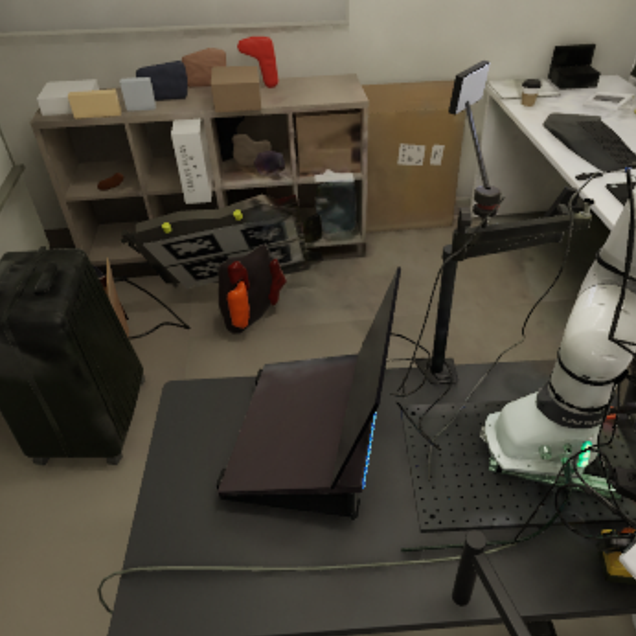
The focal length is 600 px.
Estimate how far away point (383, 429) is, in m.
1.30
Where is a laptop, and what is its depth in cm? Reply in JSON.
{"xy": [317, 436], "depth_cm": 115.6}
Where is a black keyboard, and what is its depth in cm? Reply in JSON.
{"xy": [592, 147], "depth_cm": 241.7}
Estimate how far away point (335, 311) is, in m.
2.86
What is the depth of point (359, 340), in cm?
270.7
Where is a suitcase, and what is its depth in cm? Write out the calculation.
Position in the image: (72, 353)
Edges: (1, 255), (102, 457)
Apparent size = sqrt((102 - 1)^2 + (457 - 255)^2) = 226 px
Physical size ≈ 78.0 cm
Depth = focal length * physical size / apparent size = 600 * 78.0 / 226 = 207.1 cm
